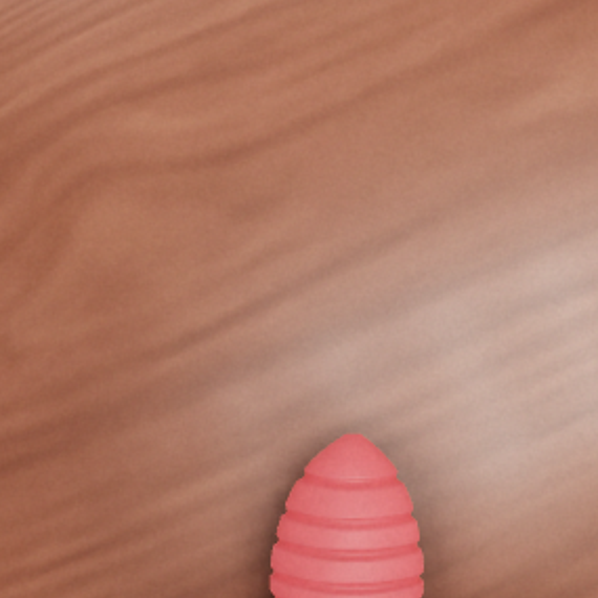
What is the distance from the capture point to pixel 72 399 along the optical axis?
123 mm

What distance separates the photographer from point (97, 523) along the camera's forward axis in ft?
0.39

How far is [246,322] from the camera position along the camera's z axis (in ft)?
0.40

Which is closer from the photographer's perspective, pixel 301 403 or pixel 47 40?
pixel 301 403

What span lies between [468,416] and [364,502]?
0.03m

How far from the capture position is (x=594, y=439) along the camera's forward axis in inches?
4.25

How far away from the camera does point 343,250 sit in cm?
12.0

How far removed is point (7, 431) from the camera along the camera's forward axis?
0.12 m

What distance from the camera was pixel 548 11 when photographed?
0.12m

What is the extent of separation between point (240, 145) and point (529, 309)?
6.3cm

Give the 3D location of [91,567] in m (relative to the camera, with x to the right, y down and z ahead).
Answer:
(-0.042, 0.051, 0.117)

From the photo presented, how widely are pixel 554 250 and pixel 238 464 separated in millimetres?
70

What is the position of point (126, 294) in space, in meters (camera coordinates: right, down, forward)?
(-0.033, -0.001, 0.125)

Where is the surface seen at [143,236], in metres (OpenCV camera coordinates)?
(-0.030, -0.012, 0.126)

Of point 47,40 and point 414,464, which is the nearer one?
point 414,464

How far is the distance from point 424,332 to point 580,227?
0.04 meters

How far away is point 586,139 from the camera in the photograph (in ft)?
0.38

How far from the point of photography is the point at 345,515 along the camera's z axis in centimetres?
9.7

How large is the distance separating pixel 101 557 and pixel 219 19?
0.364 ft

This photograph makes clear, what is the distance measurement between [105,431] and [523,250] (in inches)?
3.35
